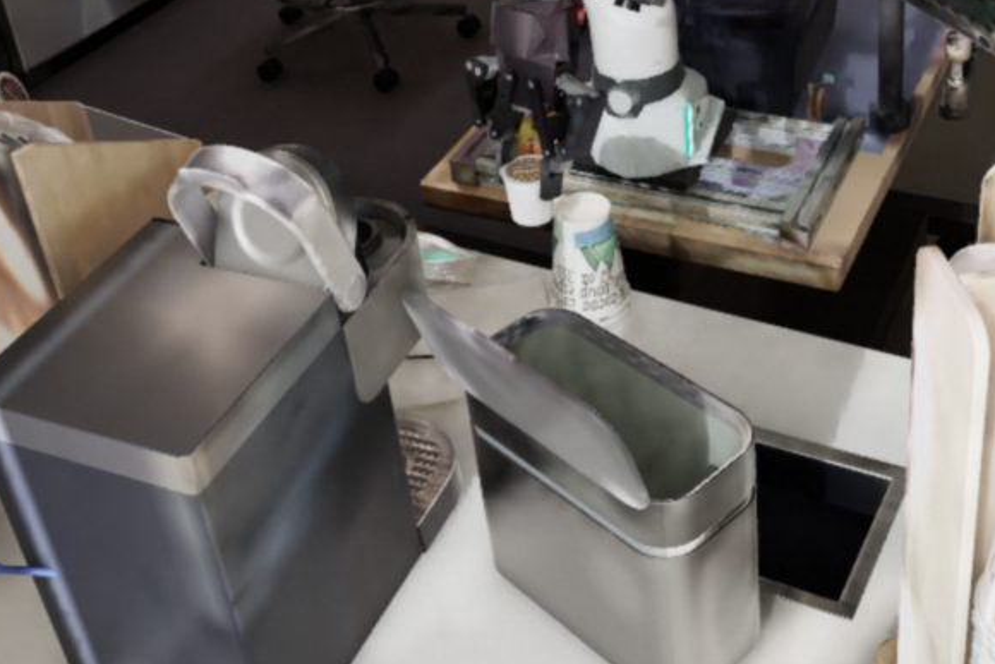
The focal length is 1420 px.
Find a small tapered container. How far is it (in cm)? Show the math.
Pixel: (517, 181)
Edges: (519, 156), (536, 226)
Span in the image = √((536 − 519)² + (226 − 156)²) = 72 px
True span ≈ 6.1 cm
Distance = focal length × true span ÷ span in the image = 1420 × 6.1 ÷ 72 = 120.3 cm
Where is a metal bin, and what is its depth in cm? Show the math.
Pixel: (615, 517)
Edges: (415, 325), (758, 605)
Span in the image = √((758 − 415)² + (605 − 325)²) = 443 px
True span ≈ 34.2 cm
Distance = focal length × true span ÷ span in the image = 1420 × 34.2 ÷ 443 = 109.6 cm
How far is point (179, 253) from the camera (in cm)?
111.3
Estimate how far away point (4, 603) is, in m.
1.25
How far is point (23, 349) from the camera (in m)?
1.02
